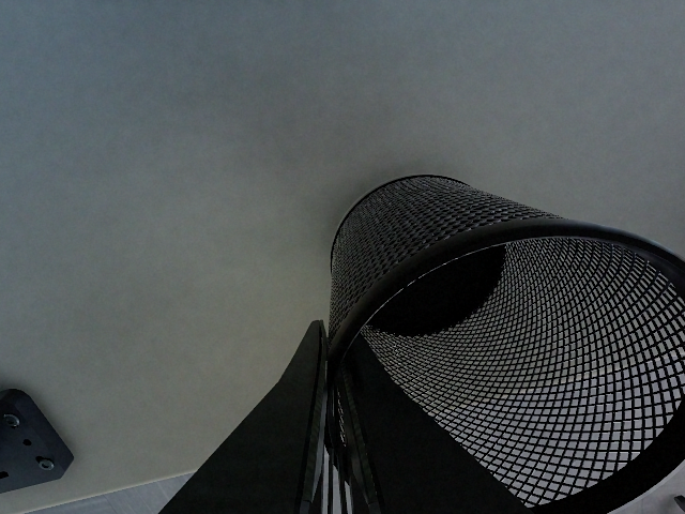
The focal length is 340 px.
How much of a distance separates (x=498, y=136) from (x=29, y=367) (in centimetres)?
30.3

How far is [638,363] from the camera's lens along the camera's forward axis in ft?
0.330

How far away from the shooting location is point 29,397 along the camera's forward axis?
203 mm

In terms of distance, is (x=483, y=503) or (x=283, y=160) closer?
(x=483, y=503)

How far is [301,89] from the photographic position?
162 mm

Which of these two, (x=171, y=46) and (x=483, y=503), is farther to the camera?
(x=171, y=46)

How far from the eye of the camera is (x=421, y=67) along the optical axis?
163mm

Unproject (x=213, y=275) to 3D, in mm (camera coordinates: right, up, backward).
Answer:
(-74, -11, -189)

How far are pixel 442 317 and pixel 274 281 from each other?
9.3 centimetres

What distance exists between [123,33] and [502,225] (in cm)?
17.8

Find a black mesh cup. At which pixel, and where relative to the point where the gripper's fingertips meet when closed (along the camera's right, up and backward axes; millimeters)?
[445,241], offset (24, 27, 30)

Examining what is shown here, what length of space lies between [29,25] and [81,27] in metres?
0.023

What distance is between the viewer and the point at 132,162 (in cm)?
16.5

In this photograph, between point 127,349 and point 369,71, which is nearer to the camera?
point 369,71

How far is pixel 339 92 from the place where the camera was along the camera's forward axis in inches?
6.44

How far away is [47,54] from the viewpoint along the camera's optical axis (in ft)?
0.481

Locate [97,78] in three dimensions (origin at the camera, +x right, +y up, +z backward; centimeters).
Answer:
(-11.4, 8.3, -15.2)

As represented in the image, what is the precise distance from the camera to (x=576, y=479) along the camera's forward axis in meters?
0.103
